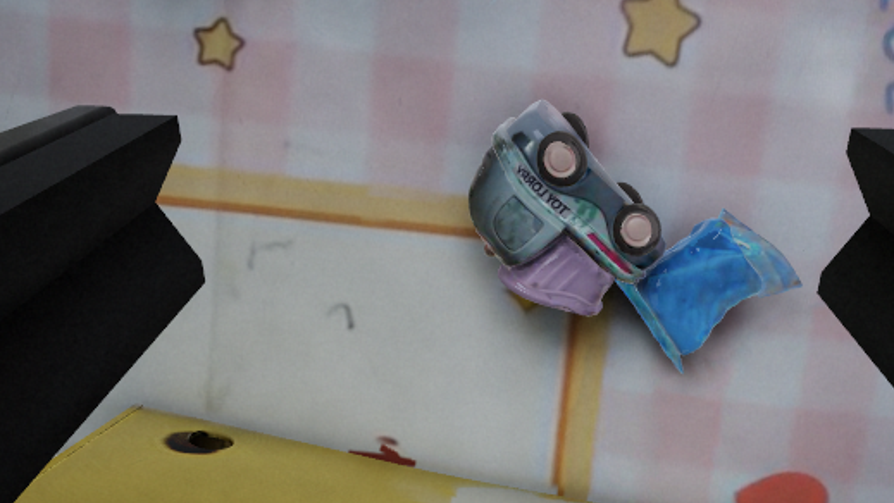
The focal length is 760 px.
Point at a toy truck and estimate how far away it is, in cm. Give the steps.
Position in the image: (526, 174)
Endpoints: (492, 138), (609, 286)
Size in pixels = sqrt((609 - 492)^2 + (286 - 138)^2) = 189 px
Physical size ≈ 5.4 cm
Depth = focal length * physical size / size in pixels = 760 * 5.4 / 189 = 21.7 cm
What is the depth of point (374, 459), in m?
0.269
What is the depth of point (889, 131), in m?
0.087
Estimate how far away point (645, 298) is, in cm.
23.9
